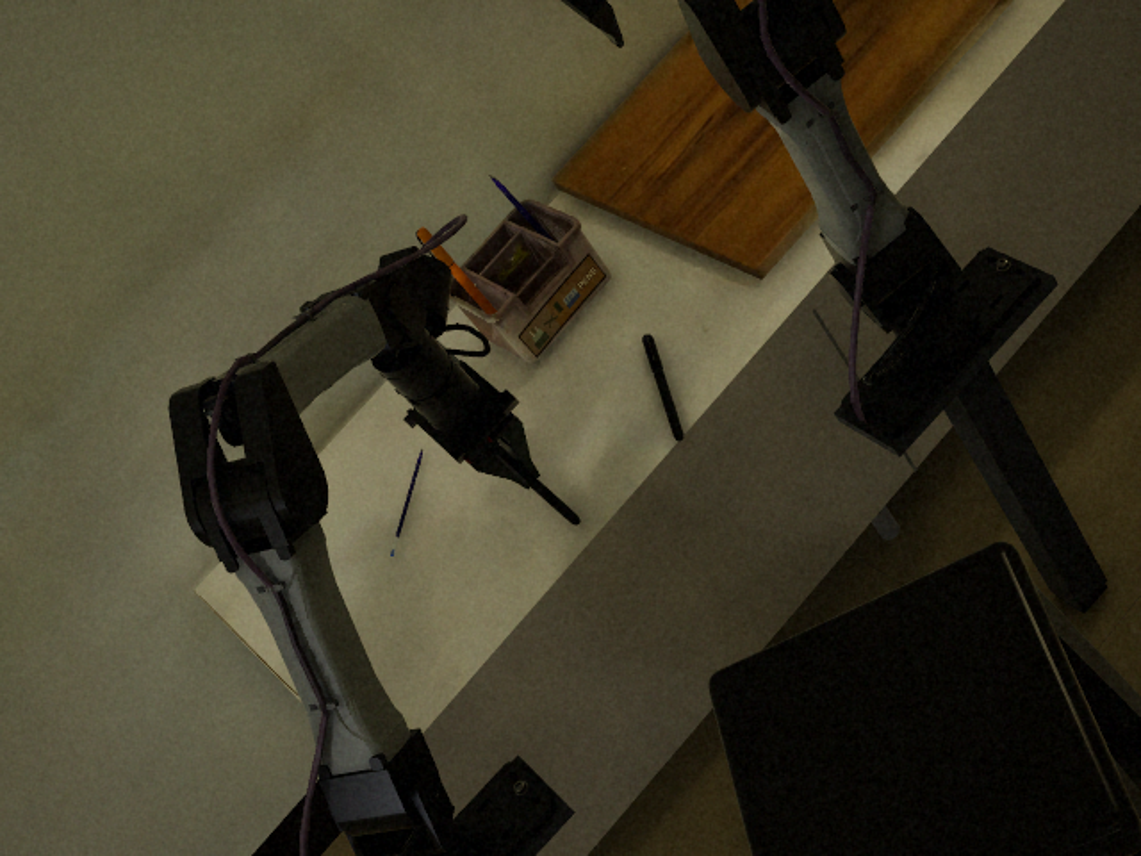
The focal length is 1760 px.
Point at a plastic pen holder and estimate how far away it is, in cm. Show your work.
Location: (525, 300)
Opposite edges: (486, 237), (575, 317)
Apparent size = sqrt((575 - 486)^2 + (317 - 237)^2) = 120 px
Real size: about 12.7 cm
Distance = focal length * real size / apparent size = 1760 * 12.7 / 120 = 186.3 cm
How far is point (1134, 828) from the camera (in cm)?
122.3
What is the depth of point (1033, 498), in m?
1.680
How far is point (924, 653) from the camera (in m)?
1.379
